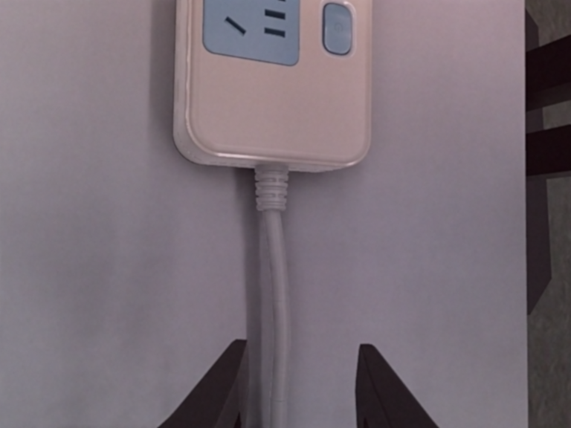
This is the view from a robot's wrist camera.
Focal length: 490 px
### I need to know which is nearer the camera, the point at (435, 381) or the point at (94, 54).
The point at (94, 54).

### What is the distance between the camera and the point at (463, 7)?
Approx. 9.5 inches.

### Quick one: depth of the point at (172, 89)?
Approx. 7.2 inches.

